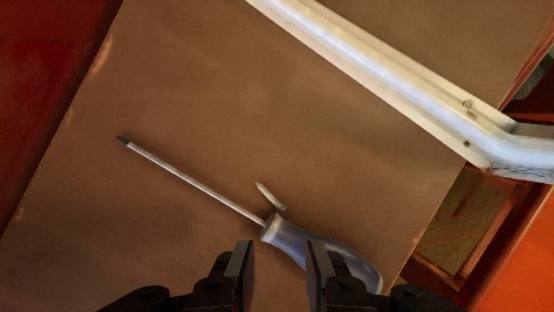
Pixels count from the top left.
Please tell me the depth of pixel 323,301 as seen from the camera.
11.0 cm
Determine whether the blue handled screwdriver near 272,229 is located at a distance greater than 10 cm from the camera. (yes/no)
yes
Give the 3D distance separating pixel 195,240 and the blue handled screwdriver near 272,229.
5.2 cm
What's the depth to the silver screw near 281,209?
21.6 cm
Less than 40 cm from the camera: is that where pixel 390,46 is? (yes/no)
yes
